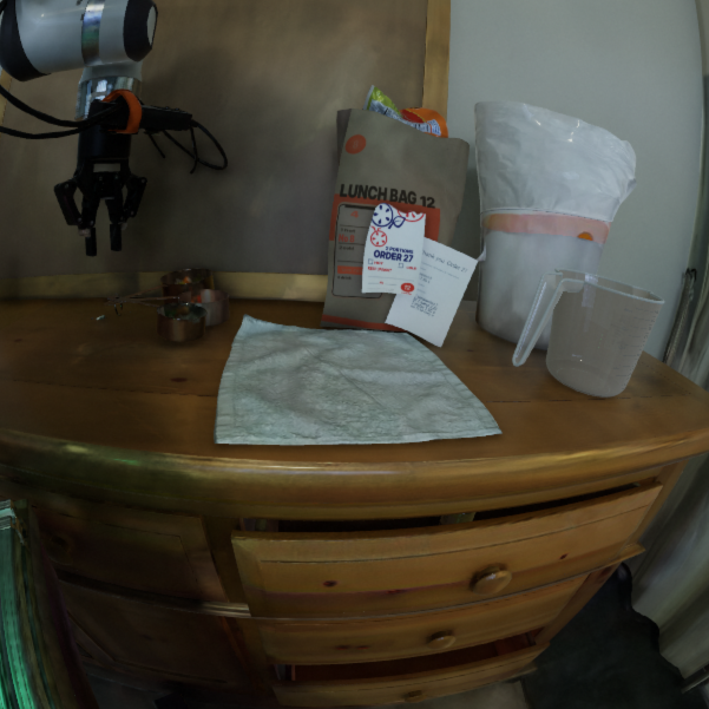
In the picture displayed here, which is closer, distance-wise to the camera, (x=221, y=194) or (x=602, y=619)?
(x=221, y=194)

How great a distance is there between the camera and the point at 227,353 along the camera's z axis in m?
0.375

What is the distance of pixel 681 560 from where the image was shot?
0.636 meters

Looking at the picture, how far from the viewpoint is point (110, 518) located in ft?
0.939

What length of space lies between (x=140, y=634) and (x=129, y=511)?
1.218 feet

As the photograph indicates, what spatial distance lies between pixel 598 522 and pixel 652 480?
0.132 m

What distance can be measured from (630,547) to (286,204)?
802 millimetres

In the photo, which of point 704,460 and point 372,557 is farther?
point 704,460

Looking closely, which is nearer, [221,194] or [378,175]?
[378,175]

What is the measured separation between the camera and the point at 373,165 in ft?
1.384

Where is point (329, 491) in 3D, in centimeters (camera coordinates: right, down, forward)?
(-1.7, 9.1, 23.4)

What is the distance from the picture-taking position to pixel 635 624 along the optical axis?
2.374 ft

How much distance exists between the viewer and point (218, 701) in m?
0.528

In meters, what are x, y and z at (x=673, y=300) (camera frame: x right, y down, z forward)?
(0.929, -0.159, 0.787)

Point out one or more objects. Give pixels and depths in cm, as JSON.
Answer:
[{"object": "snack bag", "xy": [406, 116], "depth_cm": 43.6}, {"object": "white trash container", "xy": [581, 185], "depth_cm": 35.7}, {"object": "cloth", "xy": [375, 376], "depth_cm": 34.6}, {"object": "paper bag", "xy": [427, 278], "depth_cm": 44.7}, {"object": "metal cups", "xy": [209, 304], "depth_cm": 43.2}, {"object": "clear plastic measuring pitcher", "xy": [592, 335], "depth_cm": 31.5}]

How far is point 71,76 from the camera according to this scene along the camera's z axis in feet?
1.282

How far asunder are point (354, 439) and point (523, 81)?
0.762 m

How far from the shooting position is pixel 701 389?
386 mm
